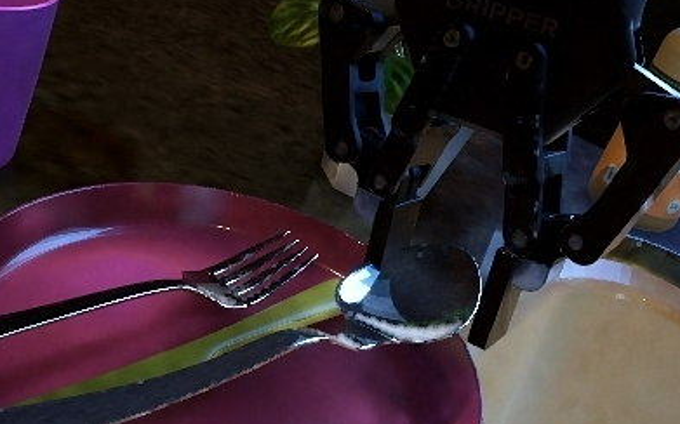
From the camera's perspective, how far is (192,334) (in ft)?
1.01

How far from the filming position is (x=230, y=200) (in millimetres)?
368

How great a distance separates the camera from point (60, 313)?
26.6 cm

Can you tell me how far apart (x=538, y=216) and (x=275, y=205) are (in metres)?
0.14

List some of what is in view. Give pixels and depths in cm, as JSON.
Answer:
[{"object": "metal spoon", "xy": [376, 303], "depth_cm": 29.0}]

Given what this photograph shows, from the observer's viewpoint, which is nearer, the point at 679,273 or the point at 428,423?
the point at 428,423

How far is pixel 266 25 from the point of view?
66.1 cm

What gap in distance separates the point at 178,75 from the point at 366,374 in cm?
27.3

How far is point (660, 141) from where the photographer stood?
236 millimetres

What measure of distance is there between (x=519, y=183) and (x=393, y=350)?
106 millimetres

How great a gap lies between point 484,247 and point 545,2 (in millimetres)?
215

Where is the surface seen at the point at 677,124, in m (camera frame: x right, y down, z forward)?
(0.098, -0.026, 0.233)

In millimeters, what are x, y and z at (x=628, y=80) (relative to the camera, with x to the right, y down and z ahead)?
(89, -40, 248)

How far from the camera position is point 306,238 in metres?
0.37

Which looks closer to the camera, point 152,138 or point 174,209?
point 174,209

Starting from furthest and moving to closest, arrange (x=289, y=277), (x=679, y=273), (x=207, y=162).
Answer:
(x=679, y=273)
(x=207, y=162)
(x=289, y=277)

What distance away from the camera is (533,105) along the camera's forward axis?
25.2 cm

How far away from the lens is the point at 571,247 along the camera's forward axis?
0.26 meters
